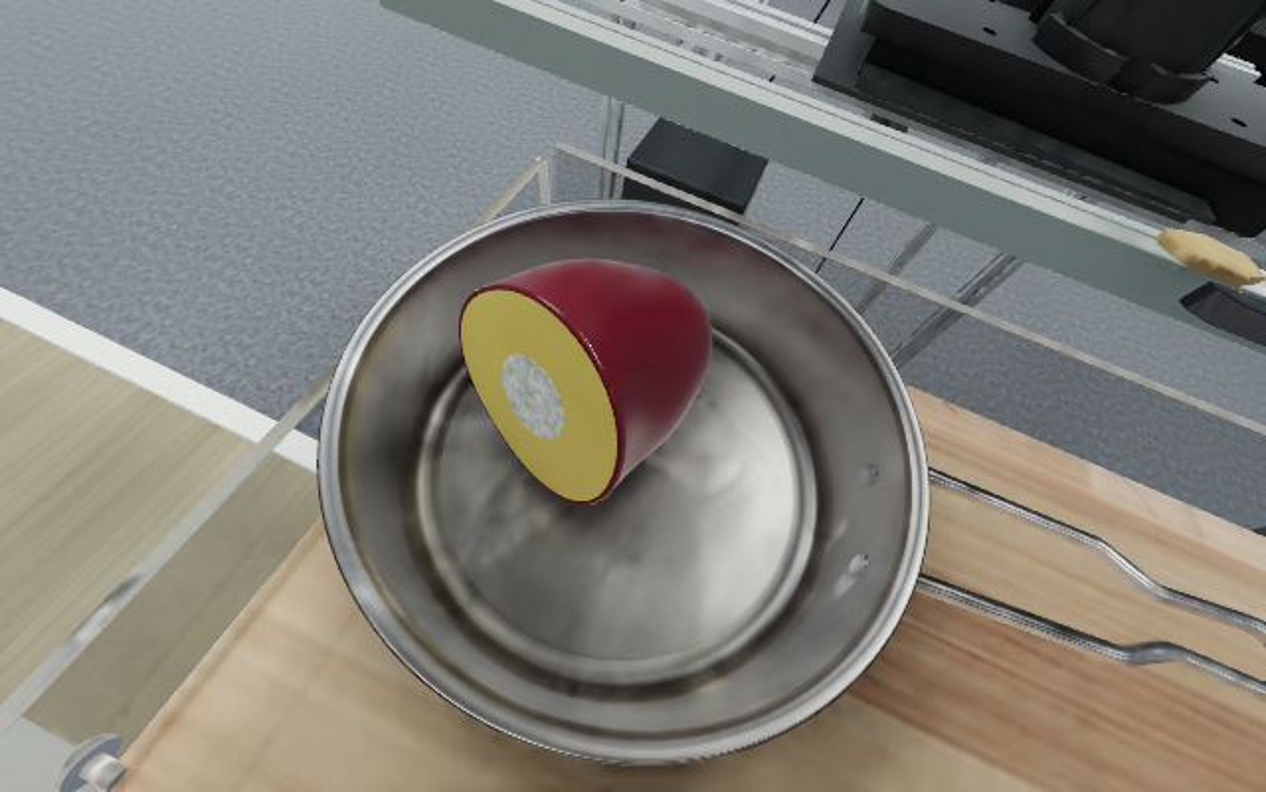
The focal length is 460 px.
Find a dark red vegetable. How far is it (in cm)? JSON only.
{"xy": [572, 347], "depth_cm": 6.7}
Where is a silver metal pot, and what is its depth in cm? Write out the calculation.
Pixel: (804, 587)
Endpoints: (757, 235), (809, 719)
Apparent span = sqrt((809 - 757)^2 + (719 - 235)^2) = 487 px
Actual span ≈ 8.7 cm
Depth = focal length * actual span / apparent span = 460 * 8.7 / 487 = 8.2 cm
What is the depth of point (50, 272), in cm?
75.9
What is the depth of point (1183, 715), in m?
0.094
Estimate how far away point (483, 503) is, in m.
0.092
